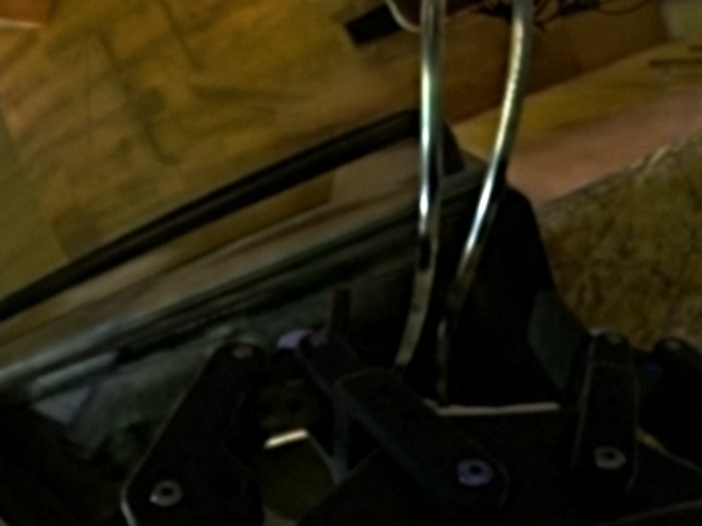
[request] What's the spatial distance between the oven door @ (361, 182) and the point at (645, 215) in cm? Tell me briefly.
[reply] It's about 23.7 cm.
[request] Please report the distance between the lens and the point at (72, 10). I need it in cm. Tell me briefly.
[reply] About 100.5 cm from the camera.
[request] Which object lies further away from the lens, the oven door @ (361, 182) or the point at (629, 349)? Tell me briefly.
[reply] The oven door @ (361, 182) is deeper.
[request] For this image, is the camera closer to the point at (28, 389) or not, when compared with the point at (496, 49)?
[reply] yes
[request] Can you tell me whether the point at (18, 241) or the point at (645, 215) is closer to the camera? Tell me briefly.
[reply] The point at (645, 215) is in front.
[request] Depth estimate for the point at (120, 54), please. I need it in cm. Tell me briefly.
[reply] Looks like 105.3 cm.
